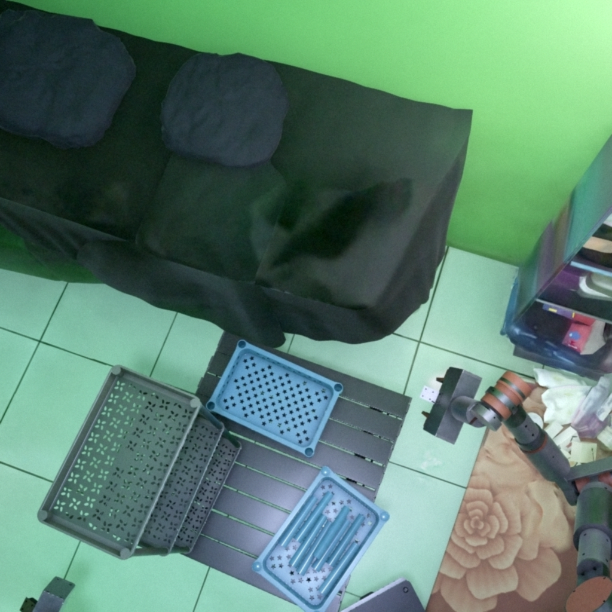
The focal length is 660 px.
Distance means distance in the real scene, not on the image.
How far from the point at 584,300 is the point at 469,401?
33.54 inches

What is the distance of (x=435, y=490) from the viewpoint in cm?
202.4

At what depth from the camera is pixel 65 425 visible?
2.119m

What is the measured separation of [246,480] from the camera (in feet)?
5.179

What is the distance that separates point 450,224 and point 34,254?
1.305 m

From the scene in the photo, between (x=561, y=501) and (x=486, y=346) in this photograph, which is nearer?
(x=561, y=501)

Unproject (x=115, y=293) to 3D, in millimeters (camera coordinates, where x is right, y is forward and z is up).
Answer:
(-652, 2256, 44)

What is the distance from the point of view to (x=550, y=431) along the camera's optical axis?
78.61 inches

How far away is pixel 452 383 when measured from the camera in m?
1.332

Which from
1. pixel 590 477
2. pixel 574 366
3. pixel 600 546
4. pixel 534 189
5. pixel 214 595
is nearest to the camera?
pixel 600 546

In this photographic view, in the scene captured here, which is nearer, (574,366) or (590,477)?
(590,477)

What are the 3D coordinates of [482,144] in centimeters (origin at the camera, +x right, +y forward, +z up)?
(44.8, 168.2, 41.0)

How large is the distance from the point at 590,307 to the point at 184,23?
133.6cm

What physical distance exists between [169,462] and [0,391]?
1.307 metres

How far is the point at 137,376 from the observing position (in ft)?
3.738

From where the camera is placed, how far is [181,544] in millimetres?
1526

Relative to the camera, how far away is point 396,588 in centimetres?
159.4
